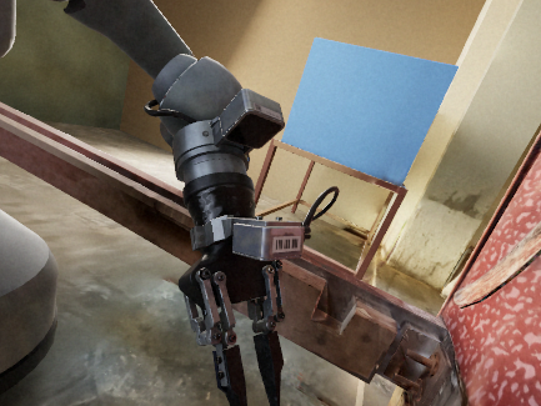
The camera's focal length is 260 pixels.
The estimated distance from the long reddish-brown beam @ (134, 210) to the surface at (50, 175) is 0.225 m.
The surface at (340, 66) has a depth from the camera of 1.116 m.
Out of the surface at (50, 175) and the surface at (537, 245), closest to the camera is the surface at (537, 245).
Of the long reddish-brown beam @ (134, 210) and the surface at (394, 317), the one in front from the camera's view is the surface at (394, 317).
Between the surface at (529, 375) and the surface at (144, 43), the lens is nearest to the surface at (529, 375).
